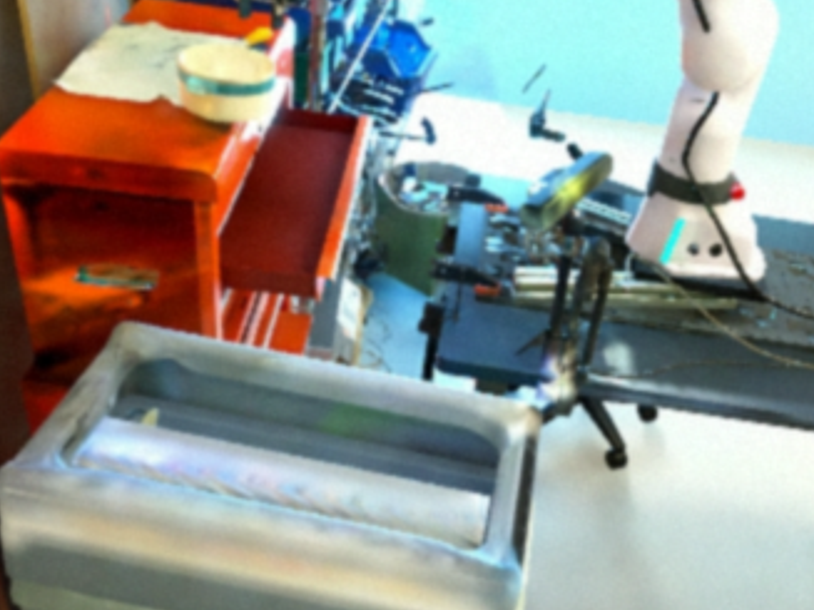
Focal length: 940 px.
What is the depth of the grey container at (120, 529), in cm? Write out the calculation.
Physical span ≈ 49.1 cm
Edges: (27, 442), (524, 544)
Span in pixels = sqrt((524 - 27)^2 + (544 - 442)^2) = 507 px
Distance = focal length * physical span / span in pixels = 940 * 49.1 / 507 = 91.0 cm
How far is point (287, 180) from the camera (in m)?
1.48
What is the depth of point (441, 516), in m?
0.95
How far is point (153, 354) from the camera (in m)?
1.06
